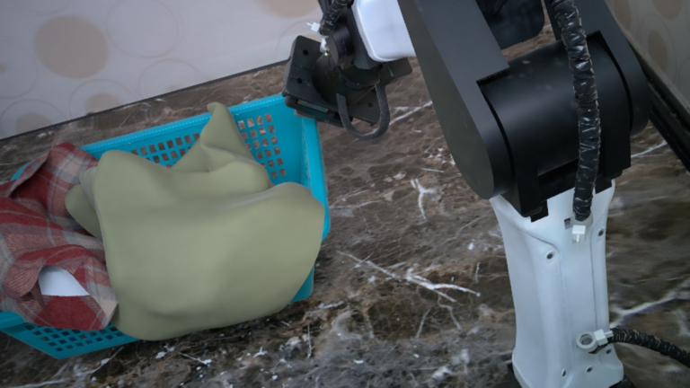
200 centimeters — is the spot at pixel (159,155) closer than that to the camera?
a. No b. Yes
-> b
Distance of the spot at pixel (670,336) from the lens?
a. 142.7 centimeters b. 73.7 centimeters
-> b
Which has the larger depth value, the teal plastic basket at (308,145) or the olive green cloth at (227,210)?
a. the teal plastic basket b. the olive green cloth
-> a
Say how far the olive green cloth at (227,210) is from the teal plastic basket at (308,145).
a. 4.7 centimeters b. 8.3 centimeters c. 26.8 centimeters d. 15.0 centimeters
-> d
